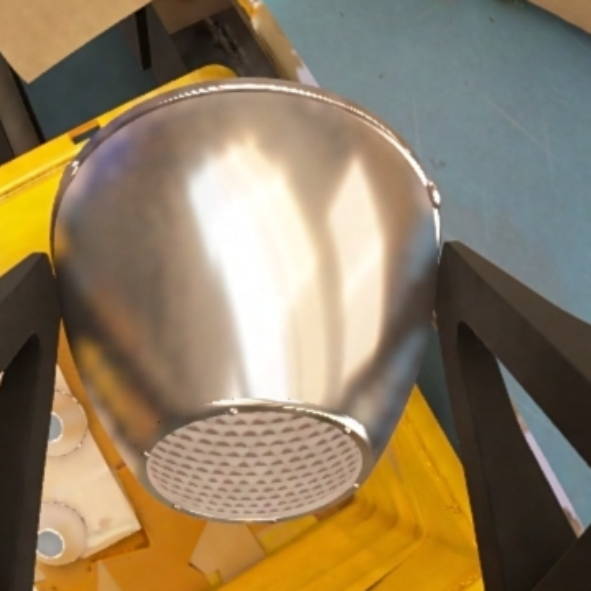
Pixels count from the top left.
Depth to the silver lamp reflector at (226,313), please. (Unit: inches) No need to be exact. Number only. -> 3
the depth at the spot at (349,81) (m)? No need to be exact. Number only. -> 0.32
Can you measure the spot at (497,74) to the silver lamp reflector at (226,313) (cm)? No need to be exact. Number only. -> 31
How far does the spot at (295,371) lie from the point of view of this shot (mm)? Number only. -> 77
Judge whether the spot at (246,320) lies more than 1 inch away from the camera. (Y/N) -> Y
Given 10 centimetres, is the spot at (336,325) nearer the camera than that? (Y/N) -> Y
